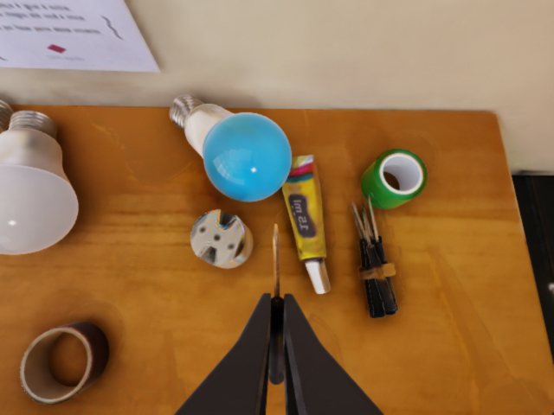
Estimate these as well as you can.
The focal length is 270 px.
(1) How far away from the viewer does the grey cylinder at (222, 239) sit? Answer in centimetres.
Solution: Approx. 15.7 centimetres
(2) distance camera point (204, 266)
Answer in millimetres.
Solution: Approx. 194 millimetres
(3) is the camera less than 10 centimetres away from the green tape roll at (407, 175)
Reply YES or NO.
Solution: NO
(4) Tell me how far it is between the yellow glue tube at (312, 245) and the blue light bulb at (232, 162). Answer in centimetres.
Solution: Approx. 7.7 centimetres
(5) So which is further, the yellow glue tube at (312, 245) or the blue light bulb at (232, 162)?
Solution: The yellow glue tube
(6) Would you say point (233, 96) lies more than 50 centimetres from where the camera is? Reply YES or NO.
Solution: NO
